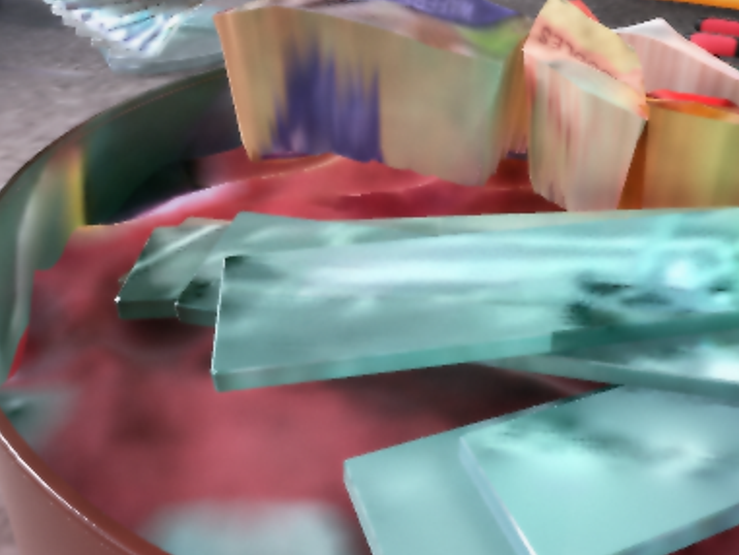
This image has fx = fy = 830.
Measured from the camera, the translucent teal strip at (x=553, y=507) is 12 centimeters away.
Taking depth into account, the spot at (x=687, y=313) and the translucent teal strip at (x=553, y=507) are 4 centimeters apart.
The spot at (x=171, y=245) appears at a camera distance of 19 centimeters.
From the lens, the spot at (x=718, y=340) is about 14 centimeters away.
Measured in 3D, the distance from the spot at (x=140, y=505) to the spot at (x=580, y=243) is 9 centimeters.
